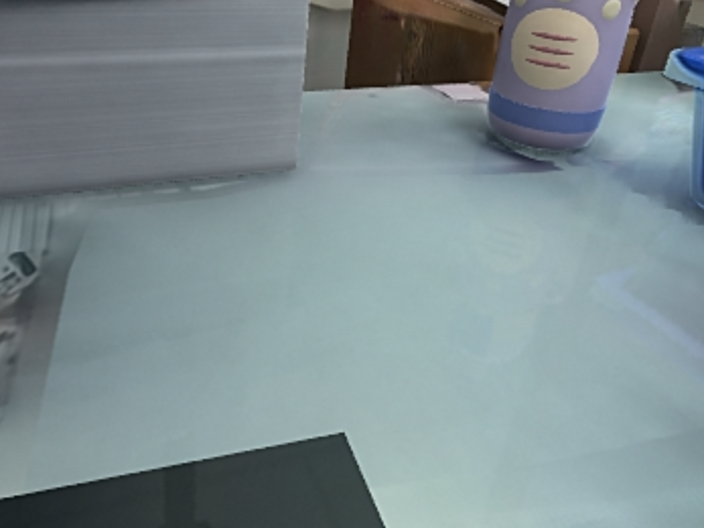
> How far from the camera would you say the surface at (78, 92) is? [millimetres]
277 mm
> How much farther off is the purple water bottle located at (552, 3) than the surface at (72, 116)? [millimetres]
83 mm
> The surface at (126, 137) to the purple water bottle located at (552, 3), how far? [millimetres]
253 mm
> When you look at this picture and think about how far things are from the camera, which would you say is nearer, the surface at (7, 11) or the surface at (546, 130)?
the surface at (7, 11)
